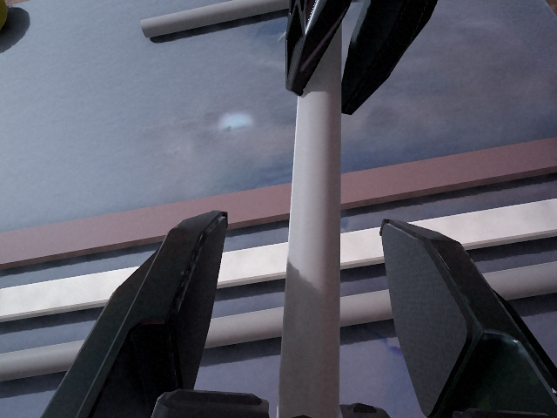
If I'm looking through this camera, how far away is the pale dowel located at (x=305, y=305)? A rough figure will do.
I'd estimate 10 centimetres.
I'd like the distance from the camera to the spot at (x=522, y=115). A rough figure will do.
25 centimetres, roughly.
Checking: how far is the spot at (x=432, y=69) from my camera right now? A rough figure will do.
The depth is 28 centimetres.
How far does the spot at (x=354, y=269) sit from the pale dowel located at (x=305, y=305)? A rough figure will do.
Around 13 centimetres.
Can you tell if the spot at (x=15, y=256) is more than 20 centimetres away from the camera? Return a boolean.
true
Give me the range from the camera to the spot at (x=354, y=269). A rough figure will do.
The camera is 22 centimetres from the spot at (x=354, y=269).
